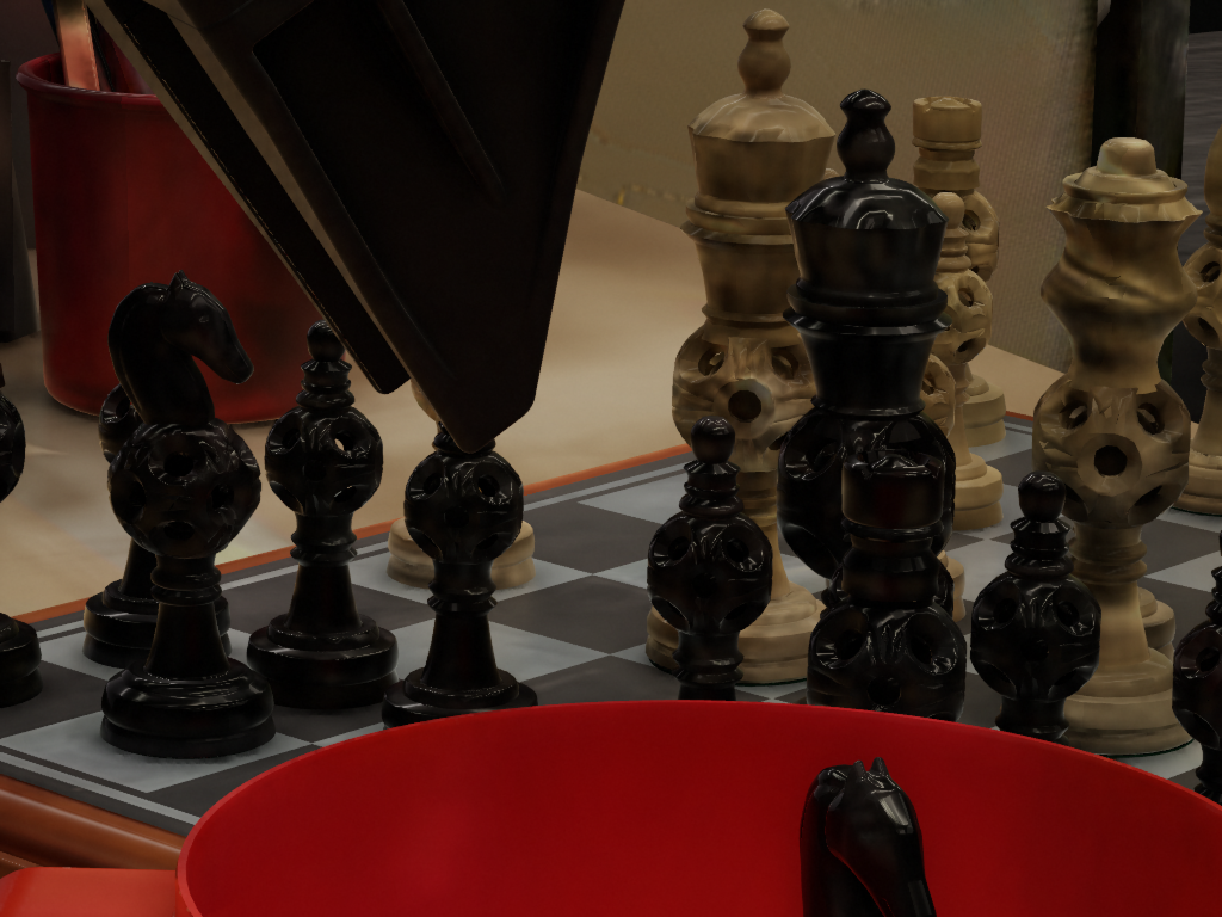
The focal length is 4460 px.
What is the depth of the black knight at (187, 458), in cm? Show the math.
Real size ≈ 8.4 cm
Edges: (187, 277), (187, 759)
Size in pixels = 759 - 277 = 482 px
Depth = focal length × real size / size in pixels = 4460 × 8.4 / 482 = 77.7 cm
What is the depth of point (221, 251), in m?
1.084
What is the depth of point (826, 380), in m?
0.748
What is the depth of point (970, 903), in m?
0.601
